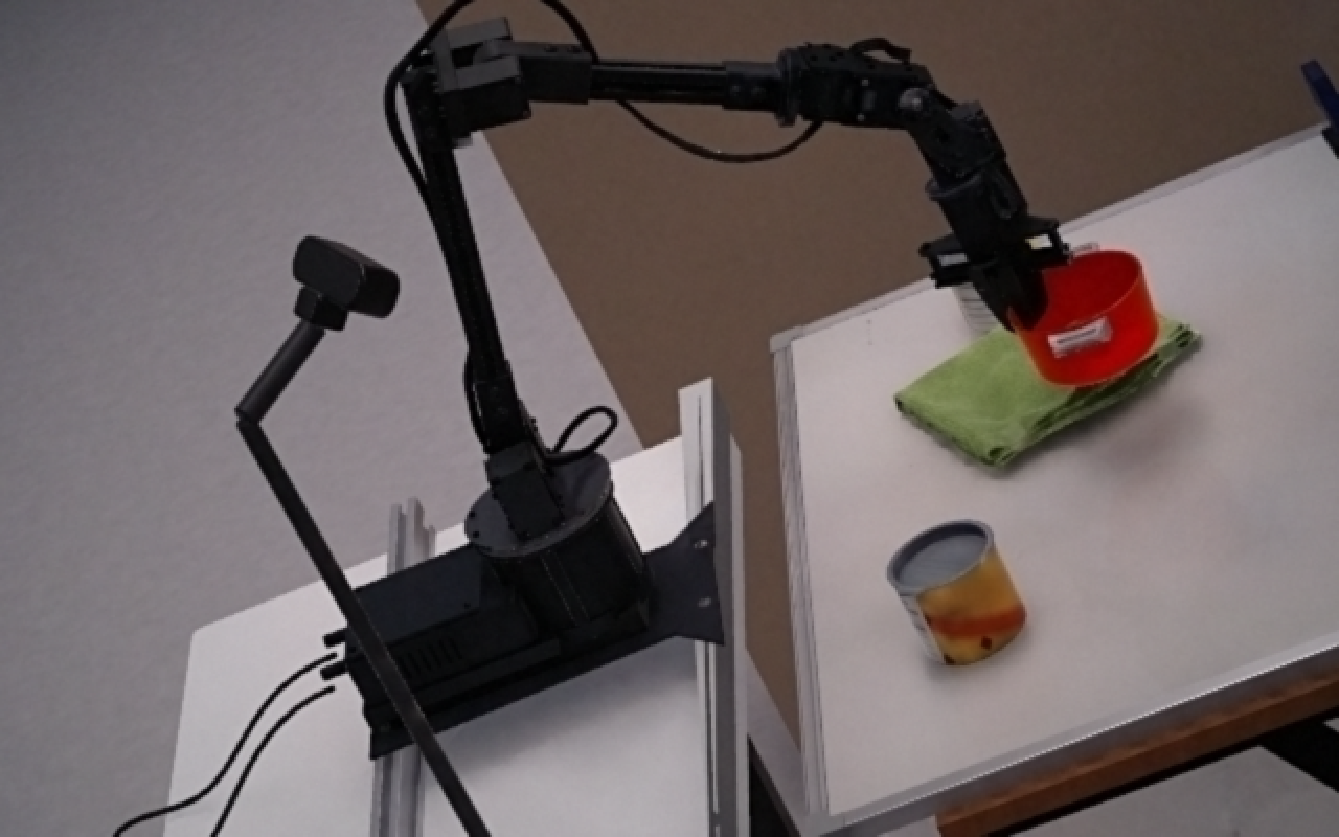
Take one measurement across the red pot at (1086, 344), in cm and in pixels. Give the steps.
Real size ≈ 8.4 cm
Edges: (1023, 347), (1146, 285)
Apparent size = sqrt((1146 - 1023)^2 + (347 - 285)^2) = 138 px
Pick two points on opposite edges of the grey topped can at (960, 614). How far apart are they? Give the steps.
Real size ≈ 6.3 cm
Edges: (918, 635), (1014, 588)
Apparent size = sqrt((1014 - 918)^2 + (635 - 588)^2) = 107 px
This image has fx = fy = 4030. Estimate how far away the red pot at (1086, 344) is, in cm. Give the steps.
Distance = focal length * real size / apparent size = 4030 * 8.4 / 138 = 245.3 cm
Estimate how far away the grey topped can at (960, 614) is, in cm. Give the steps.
Distance = focal length * real size / apparent size = 4030 * 6.3 / 107 = 237.3 cm
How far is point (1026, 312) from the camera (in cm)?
248.3
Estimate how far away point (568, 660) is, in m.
2.534
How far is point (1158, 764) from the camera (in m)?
2.249
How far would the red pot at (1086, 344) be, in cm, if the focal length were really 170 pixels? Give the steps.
Distance = focal length * real size / apparent size = 170 * 8.4 / 138 = 10.3 cm
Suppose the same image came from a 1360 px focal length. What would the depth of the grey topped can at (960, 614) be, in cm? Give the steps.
Distance = focal length * real size / apparent size = 1360 * 6.3 / 107 = 80.1 cm
